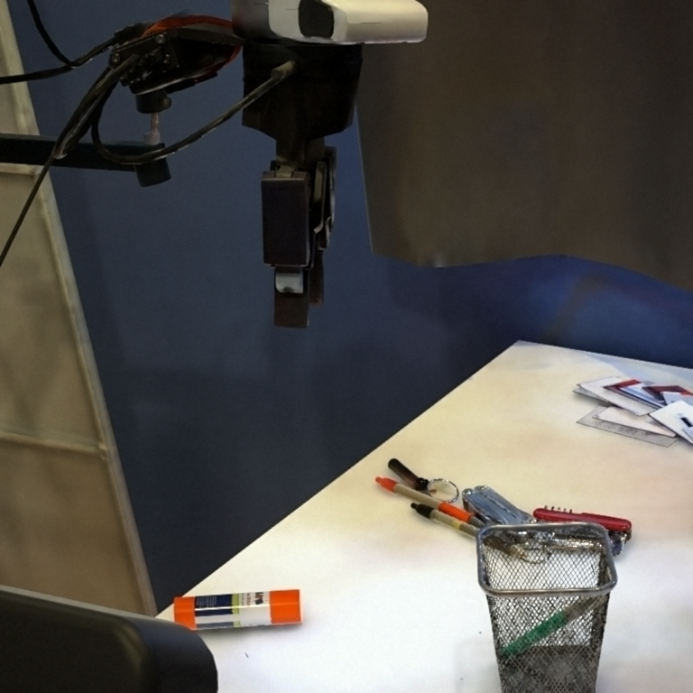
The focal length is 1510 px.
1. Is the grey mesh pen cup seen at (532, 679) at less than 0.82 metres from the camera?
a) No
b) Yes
a) No
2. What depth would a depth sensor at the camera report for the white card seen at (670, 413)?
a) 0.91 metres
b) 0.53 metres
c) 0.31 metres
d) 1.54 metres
d) 1.54 metres
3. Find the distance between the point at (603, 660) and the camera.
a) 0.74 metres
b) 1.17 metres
b) 1.17 metres
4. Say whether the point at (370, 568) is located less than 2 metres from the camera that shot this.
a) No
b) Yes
b) Yes
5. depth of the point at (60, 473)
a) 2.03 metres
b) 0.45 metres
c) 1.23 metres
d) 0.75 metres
a) 2.03 metres
